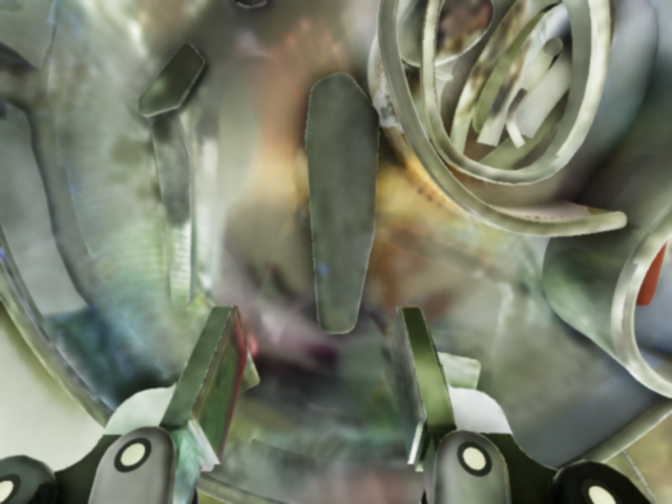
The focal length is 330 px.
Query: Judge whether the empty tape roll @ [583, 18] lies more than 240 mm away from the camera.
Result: No
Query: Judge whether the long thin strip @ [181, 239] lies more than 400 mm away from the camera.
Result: No
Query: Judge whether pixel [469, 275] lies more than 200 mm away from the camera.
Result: No
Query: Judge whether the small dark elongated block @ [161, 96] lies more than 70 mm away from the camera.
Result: Yes
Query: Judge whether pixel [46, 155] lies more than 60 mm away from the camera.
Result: Yes
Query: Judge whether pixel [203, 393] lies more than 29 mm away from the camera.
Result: Yes
